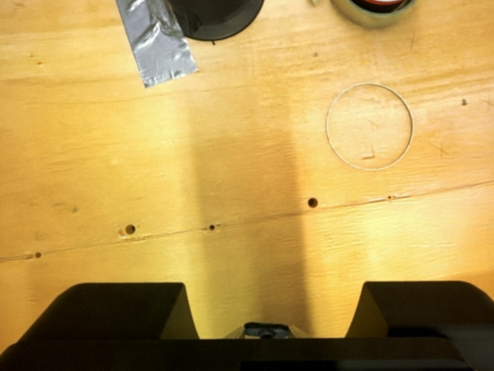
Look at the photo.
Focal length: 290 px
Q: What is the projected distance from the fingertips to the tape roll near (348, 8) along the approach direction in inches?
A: 6.8 in or so.
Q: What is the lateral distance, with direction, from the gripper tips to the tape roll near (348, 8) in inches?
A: From here, 2.9 in to the right.
